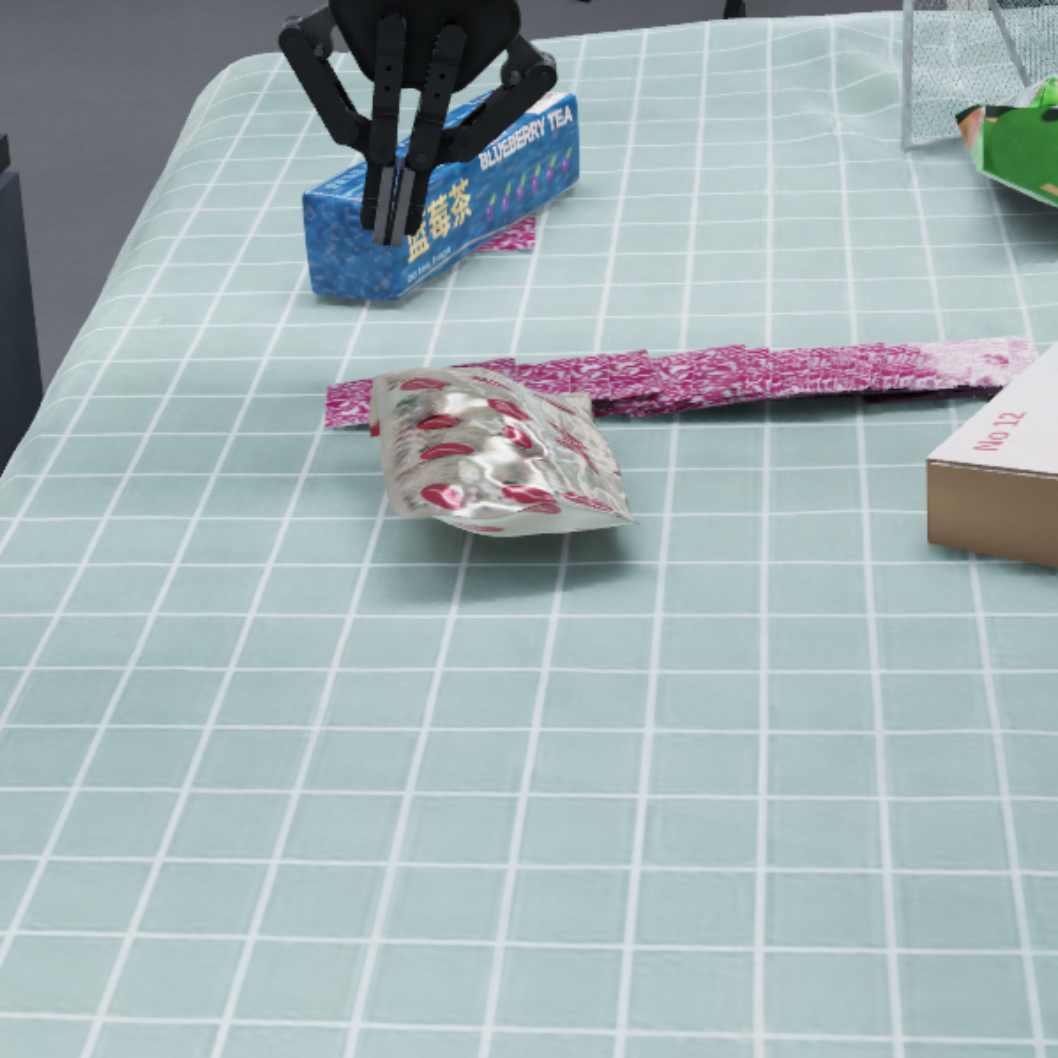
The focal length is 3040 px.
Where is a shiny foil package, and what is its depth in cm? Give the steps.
Pixel: (461, 465)
Edge pixels: (381, 452), (612, 452)
Size in the image = 612 - 381 = 231 px
Real size ~ 9.4 cm
Depth = focal length * real size / size in the image = 3040 * 9.4 / 231 = 123.7 cm
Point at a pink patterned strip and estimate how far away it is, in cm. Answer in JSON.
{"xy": [707, 389], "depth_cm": 132.3}
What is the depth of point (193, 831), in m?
1.015
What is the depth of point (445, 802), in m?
1.017
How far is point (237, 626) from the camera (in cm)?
116.4
